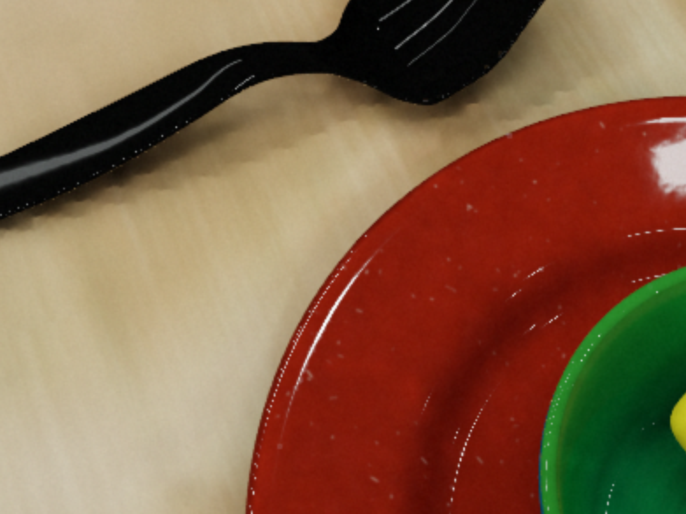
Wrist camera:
Looking at the surface at (379, 346) and the surface at (218, 171), the camera sits closer to the surface at (379, 346).
Of the pair the surface at (578, 400) and the black spoon at pixel (385, 48), the one farther out is the black spoon at pixel (385, 48).
From the viewpoint of this photo, the surface at (497, 178) is 13.8 inches away.
